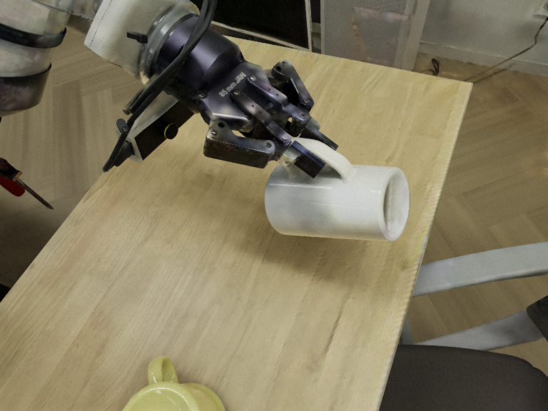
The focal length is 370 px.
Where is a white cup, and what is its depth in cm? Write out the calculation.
Pixel: (317, 207)
Edge pixels: (266, 183), (410, 197)
Span in the image = √((410 − 266)² + (197 − 183)²) = 145 px
True span ≈ 14.3 cm
Distance = focal length × true span / span in the image = 370 × 14.3 / 145 = 36.5 cm
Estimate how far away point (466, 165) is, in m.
1.329
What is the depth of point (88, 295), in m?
0.515
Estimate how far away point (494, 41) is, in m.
1.476
